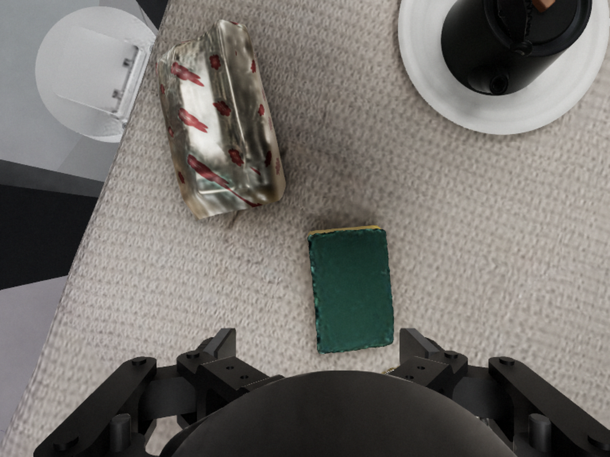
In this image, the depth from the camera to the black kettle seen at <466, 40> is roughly 26.3 cm.
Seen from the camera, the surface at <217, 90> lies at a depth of 25.8 cm.
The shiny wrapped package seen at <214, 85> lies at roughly 25.8 cm from the camera.
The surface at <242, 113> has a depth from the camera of 25.7 cm.
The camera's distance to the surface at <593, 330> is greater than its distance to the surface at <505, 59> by 5.1 cm.
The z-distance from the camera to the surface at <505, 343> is 30.2 cm.
